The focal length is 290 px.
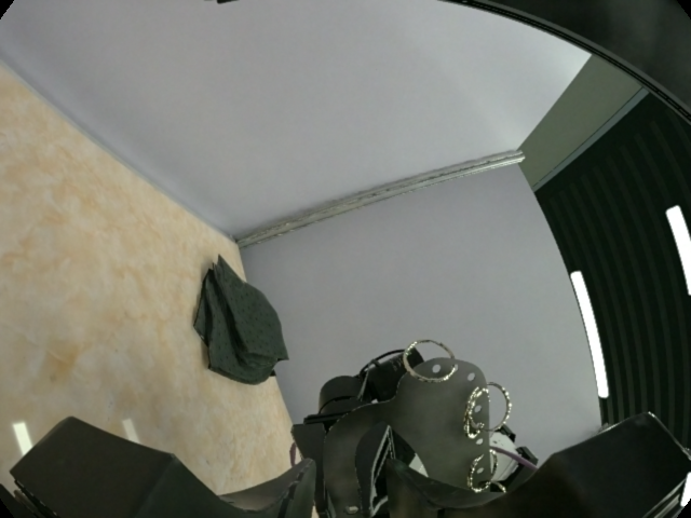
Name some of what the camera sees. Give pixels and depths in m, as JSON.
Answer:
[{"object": "grey metal plate", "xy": [436, 413], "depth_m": 0.111}, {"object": "dark grey folded cloth", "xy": [238, 315], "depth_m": 0.480}]

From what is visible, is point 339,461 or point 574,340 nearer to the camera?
point 339,461

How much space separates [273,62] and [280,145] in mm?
186

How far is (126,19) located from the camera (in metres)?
0.158

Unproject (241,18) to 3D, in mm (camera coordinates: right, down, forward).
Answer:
(-114, -262, 225)

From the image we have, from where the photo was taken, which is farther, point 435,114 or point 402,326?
point 402,326

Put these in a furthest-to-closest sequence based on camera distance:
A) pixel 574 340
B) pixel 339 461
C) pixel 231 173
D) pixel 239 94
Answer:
pixel 574 340 → pixel 231 173 → pixel 239 94 → pixel 339 461

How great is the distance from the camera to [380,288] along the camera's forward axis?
76.4 cm

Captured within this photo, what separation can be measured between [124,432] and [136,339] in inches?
4.15

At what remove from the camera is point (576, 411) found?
2.124 ft

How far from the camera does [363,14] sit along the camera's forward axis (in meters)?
0.266

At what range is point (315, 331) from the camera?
743 mm

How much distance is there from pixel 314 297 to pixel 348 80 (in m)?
0.541

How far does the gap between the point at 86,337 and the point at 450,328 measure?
2.519 feet

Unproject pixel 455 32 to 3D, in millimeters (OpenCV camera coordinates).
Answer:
(164, -338, 318)

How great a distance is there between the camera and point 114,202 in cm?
27.1

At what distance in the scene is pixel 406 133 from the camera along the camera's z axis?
57.1 centimetres

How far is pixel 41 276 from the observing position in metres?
0.143
